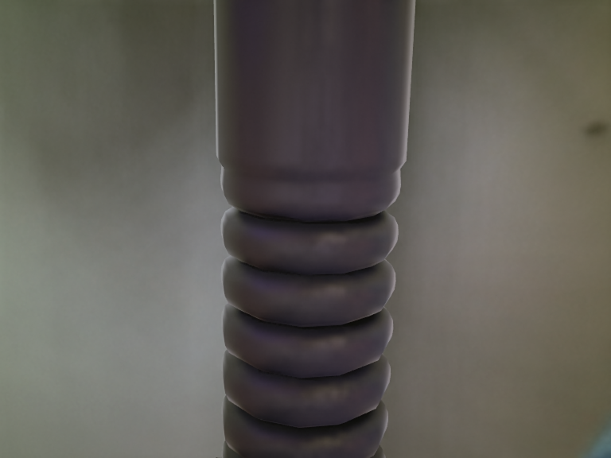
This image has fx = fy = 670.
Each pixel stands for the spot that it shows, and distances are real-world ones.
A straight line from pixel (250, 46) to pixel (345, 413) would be four centimetres long.
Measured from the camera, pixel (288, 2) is seven centimetres away.
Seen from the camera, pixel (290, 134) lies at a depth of seven centimetres.
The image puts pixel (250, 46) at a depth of seven centimetres.
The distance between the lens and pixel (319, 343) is eight centimetres.
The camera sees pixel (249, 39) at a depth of seven centimetres.
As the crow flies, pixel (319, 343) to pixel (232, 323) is one centimetre.
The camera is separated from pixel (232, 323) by eight centimetres.
